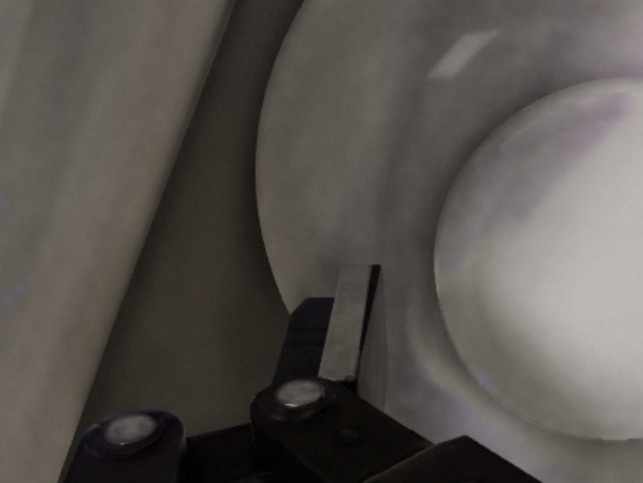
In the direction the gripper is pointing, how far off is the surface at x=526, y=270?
About 1.3 cm.
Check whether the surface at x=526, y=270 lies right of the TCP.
no
